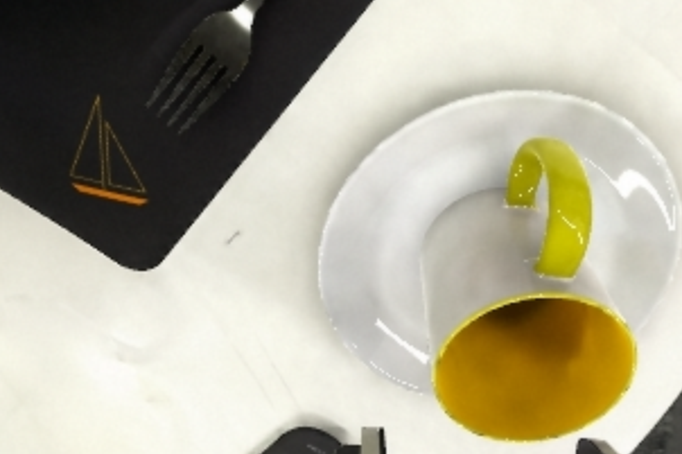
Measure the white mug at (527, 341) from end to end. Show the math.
Real size: about 12.2 cm
Opposite edges: (483, 190), (555, 437)
Size in the image = sqrt((555 - 483)^2 + (437 - 190)^2) = 257 px
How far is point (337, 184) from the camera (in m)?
0.283
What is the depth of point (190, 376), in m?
0.364
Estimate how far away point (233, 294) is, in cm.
32.5
